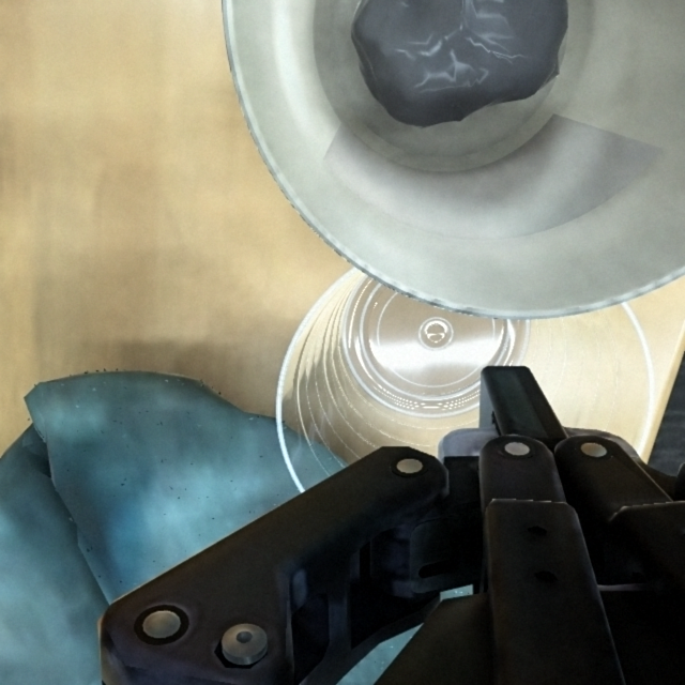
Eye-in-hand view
In terms of distance from the camera, by what margin does pixel (x=82, y=66) exceed pixel (x=567, y=314), in inches? A rough figure will do. Leave out the unit.
4
In terms of distance from the camera, by what margin does pixel (x=56, y=104) exceed pixel (x=628, y=643), in inches? A rough figure will do. Leave out the unit.
6
In terms of distance from the camera, by what margin does pixel (x=333, y=147) exceed pixel (x=385, y=467), in inches? A rough figure will do. Leave out the unit.
2
Depth of pixel (x=60, y=318) from the viewer, in inches? A rough figure will do. Leave out the unit.
10
What's the length of the vector from pixel (x=56, y=104) to pixel (x=60, y=318), in inches? A rough figure will do. Leave out the unit.
3
Next, the distance between pixel (x=385, y=467) and pixel (x=333, y=147). I need it in inches. A rough figure will do. Leave out the unit.
4
